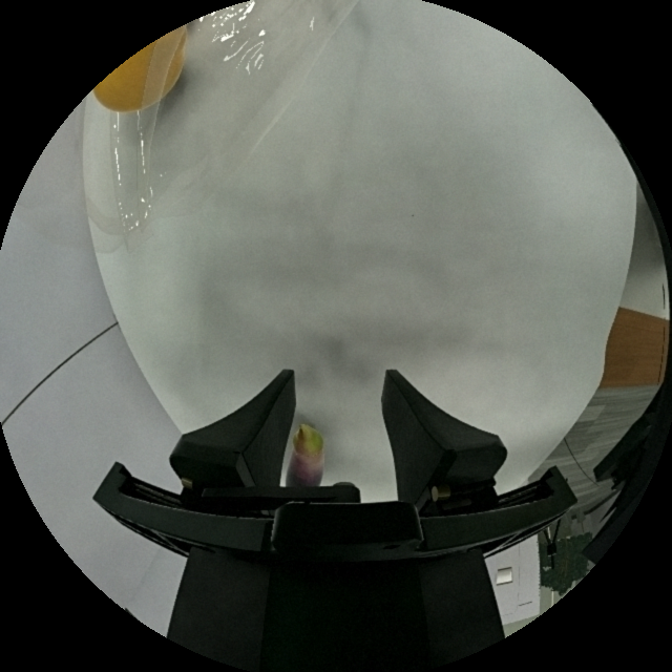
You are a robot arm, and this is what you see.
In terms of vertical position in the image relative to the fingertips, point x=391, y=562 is further down.
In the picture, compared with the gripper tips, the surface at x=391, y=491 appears lower.
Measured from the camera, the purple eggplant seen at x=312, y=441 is 196 millimetres away.
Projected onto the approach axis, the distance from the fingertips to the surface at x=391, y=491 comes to 65 millimetres.
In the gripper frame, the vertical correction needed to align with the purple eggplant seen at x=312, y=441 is 93 millimetres down.
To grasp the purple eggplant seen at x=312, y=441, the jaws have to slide left.
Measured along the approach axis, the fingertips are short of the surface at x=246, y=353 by 76 millimetres.
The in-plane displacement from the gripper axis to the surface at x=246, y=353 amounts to 81 millimetres left and 24 millimetres down.
